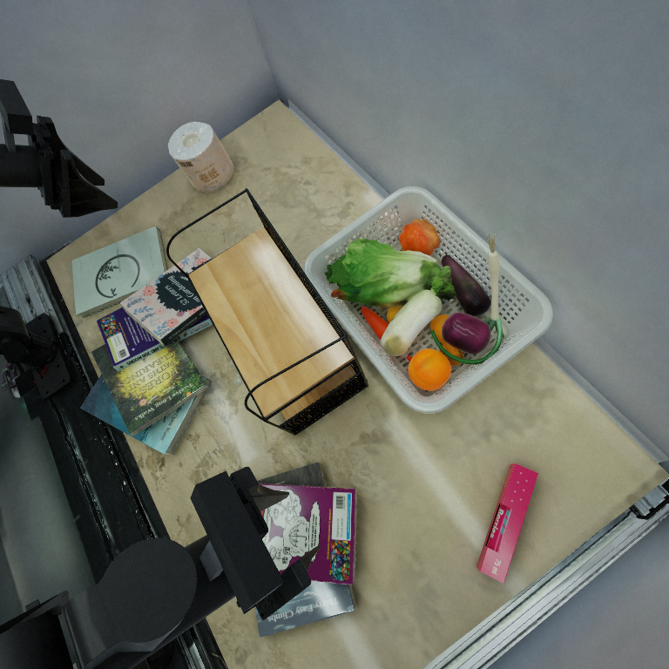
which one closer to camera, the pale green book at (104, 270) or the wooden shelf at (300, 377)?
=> the wooden shelf
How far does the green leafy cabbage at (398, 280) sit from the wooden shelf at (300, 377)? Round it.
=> 24 centimeters
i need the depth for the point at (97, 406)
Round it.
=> 78 centimeters
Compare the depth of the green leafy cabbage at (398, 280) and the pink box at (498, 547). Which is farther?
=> the green leafy cabbage
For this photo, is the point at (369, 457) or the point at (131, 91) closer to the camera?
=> the point at (369, 457)
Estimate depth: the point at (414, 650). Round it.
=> 58 centimeters
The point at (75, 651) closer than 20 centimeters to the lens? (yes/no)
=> no
